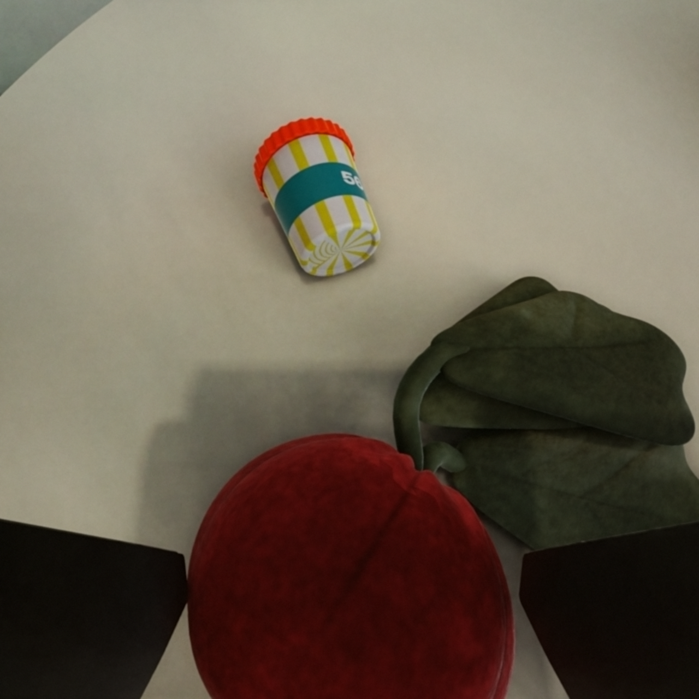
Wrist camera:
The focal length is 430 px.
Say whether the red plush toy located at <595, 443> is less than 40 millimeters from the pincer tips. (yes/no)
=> no
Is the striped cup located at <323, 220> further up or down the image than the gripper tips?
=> up
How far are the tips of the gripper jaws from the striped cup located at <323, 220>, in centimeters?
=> approximately 11.7 centimeters
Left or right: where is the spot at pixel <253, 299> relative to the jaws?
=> left
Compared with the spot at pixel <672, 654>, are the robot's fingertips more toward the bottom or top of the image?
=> top
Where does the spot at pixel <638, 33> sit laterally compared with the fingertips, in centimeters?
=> right 17.6 centimeters
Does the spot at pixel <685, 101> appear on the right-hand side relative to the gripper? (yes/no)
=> yes
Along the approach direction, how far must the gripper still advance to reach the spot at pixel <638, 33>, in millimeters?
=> approximately 223 millimeters
